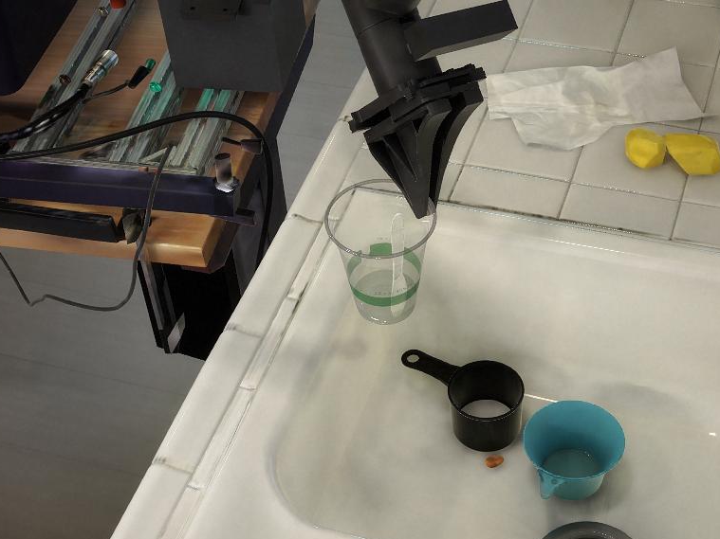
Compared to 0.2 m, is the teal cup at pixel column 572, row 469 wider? no
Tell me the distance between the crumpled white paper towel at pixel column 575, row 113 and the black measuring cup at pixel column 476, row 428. 0.35 m
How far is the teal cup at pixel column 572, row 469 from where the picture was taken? 1.34 m
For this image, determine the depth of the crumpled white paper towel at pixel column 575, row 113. 1.42 m
